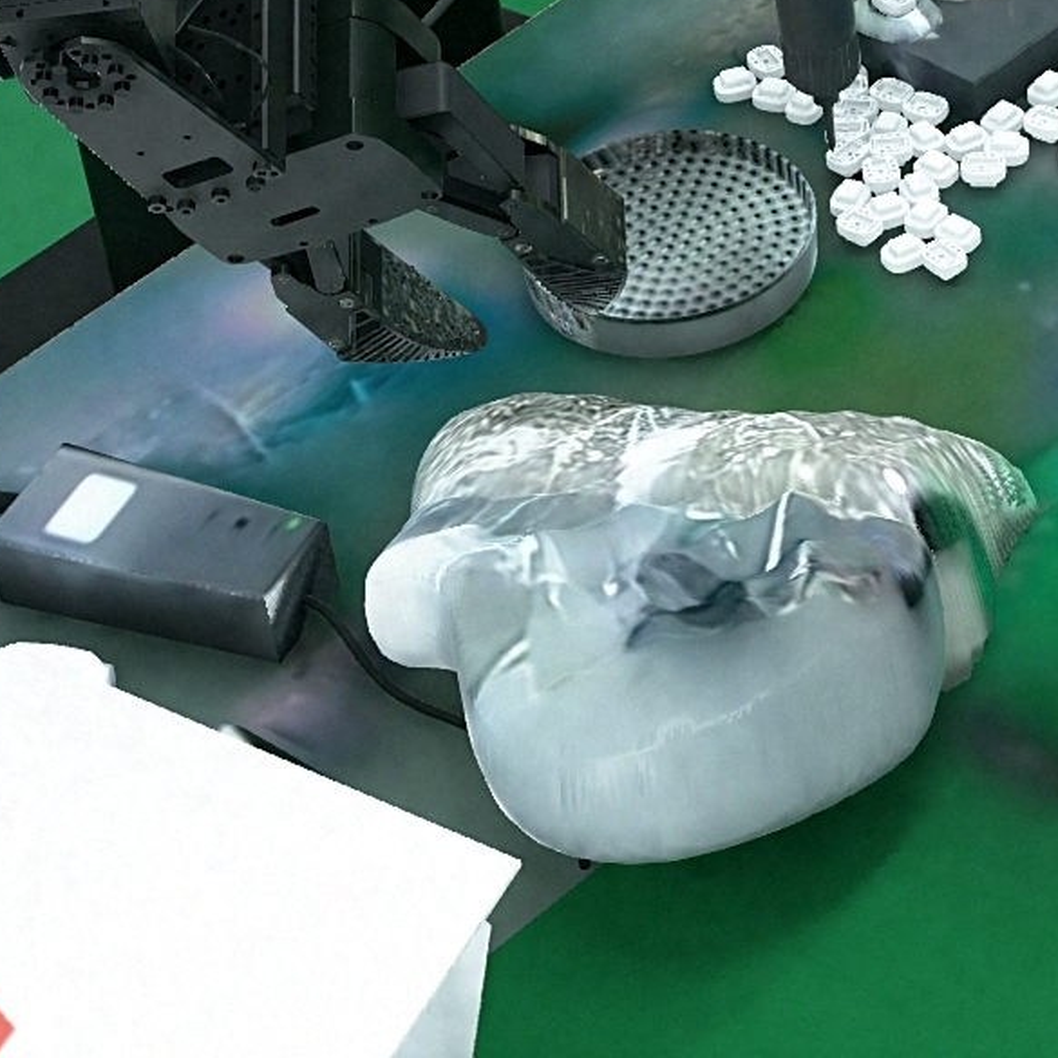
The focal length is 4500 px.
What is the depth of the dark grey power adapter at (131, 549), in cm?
160.1
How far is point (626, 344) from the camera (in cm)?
164.3
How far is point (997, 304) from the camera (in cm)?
164.7
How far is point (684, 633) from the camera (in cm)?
142.2
